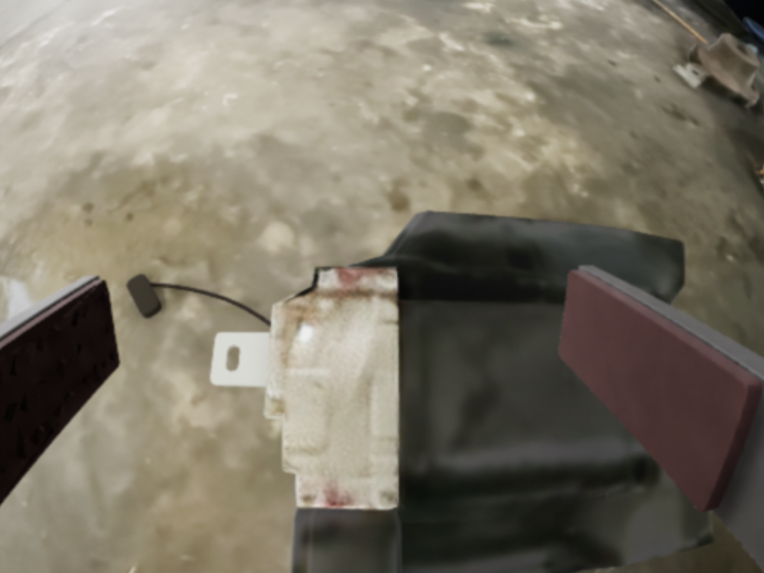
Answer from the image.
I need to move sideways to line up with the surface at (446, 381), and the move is 0.048 m right.
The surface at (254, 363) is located 0.140 m from the end effector's fingertips.
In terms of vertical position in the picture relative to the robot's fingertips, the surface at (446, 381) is further down.
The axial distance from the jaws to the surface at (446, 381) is 0.104 m.
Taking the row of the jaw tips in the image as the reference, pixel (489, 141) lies above it.
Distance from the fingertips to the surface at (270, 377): 0.124 m.
